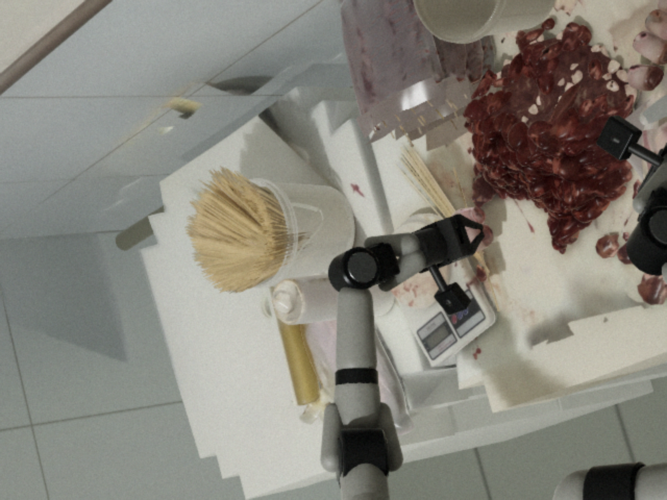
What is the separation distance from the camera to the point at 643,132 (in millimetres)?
2168

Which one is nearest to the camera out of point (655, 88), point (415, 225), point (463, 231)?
point (655, 88)

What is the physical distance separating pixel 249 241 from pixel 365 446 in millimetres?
621

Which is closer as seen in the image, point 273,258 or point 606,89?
point 606,89

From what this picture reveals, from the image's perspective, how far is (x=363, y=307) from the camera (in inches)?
87.78

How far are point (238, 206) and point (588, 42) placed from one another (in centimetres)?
69.4

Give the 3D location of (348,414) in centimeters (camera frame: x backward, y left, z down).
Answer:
(-219.1, -2.2, 23.7)

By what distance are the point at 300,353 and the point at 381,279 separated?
0.503m

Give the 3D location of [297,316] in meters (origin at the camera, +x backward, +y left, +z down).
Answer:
(-2.499, 0.059, 0.109)

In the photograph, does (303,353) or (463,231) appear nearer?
(463,231)

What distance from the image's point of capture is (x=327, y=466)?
215.4 cm

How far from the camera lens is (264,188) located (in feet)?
8.607

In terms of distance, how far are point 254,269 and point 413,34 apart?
49.4 centimetres

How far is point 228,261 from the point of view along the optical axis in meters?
2.649

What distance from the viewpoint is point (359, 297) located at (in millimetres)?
2232

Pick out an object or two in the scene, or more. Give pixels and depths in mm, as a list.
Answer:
- bagged meat skewers (374,41): 2394 mm

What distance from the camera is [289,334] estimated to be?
108.42 inches

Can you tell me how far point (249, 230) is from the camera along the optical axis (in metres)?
2.642
